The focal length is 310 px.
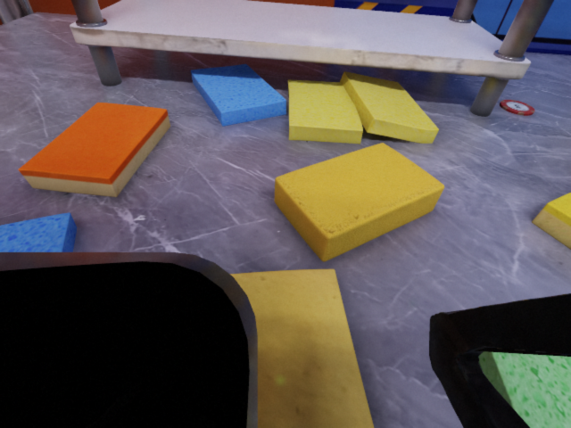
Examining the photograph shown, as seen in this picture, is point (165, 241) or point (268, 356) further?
point (165, 241)

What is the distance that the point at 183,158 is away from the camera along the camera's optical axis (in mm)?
284

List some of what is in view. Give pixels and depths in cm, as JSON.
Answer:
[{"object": "blue cleaning sponge", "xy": [230, 107], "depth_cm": 32.5}, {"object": "orange cleaning sponge", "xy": [102, 167], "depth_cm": 23.5}, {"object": "small round chip", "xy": [514, 107], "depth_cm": 39.9}, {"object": "yellow cleaning sponge", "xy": [374, 180], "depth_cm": 23.1}]

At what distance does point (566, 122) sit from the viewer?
38.1 centimetres

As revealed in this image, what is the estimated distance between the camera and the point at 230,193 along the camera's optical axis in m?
0.253

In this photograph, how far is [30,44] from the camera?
0.473m

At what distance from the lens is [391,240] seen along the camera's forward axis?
226mm

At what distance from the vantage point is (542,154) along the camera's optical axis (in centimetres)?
32.3

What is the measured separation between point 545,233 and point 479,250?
0.064m

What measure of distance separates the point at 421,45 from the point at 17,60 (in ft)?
1.719

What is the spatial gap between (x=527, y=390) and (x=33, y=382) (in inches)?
7.26

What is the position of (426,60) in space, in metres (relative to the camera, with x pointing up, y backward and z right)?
(0.163, -0.332, 0.150)

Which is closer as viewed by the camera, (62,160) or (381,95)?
(62,160)

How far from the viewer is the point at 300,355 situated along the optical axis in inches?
5.68

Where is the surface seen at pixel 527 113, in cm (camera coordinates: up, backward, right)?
(12.4, -38.7, 30.0)

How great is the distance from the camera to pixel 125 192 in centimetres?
24.7

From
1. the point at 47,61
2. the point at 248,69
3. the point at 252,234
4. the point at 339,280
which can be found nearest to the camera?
the point at 339,280

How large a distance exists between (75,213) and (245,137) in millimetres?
162
